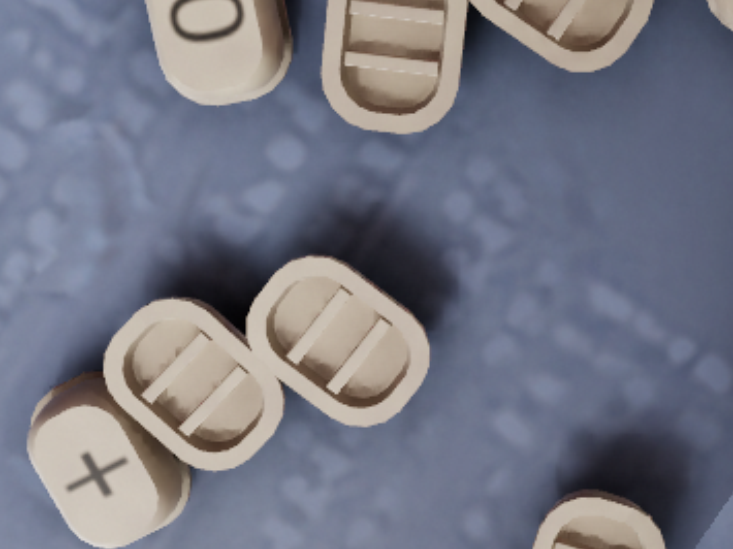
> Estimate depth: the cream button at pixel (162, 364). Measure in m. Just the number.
0.111
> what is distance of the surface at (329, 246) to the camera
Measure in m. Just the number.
0.112
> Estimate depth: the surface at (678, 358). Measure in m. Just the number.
0.111
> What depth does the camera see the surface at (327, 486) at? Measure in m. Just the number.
0.115
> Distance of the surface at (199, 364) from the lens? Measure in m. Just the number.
0.111
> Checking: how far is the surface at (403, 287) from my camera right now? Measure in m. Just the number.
0.112
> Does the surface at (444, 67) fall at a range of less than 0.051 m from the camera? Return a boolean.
false
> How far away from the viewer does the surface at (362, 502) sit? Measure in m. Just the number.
0.115
